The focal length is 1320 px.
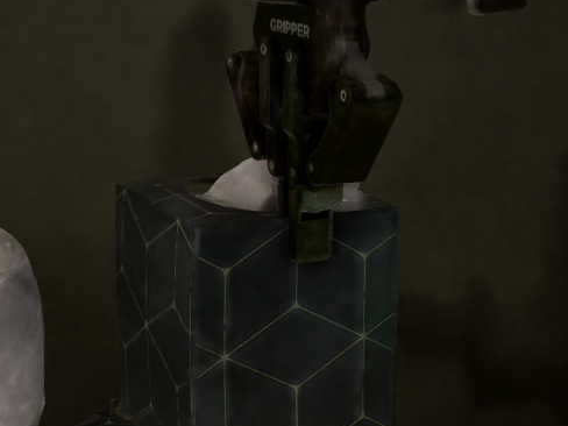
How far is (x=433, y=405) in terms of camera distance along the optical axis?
3.853 ft

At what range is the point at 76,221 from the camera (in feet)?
3.326

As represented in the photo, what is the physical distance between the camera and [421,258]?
1.141 m

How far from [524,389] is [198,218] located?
650 mm

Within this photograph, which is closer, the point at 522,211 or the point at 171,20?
the point at 171,20

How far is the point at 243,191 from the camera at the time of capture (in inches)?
27.20

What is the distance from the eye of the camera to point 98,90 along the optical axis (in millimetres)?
1001

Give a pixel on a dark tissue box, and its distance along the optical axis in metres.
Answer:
(283, 332), 0.654 metres

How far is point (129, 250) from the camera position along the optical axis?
0.698 m

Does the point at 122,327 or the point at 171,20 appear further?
the point at 171,20

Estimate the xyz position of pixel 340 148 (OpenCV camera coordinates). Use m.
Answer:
(0.025, -0.029, 0.593)

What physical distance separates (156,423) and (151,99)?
1.265 feet

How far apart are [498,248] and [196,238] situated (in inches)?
23.39

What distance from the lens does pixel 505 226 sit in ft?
3.832

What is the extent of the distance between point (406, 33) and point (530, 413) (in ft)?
1.242

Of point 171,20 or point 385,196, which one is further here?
point 385,196

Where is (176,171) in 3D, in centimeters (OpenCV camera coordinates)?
(-8.4, -3.2, 103.8)

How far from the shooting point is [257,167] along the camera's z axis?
0.699m
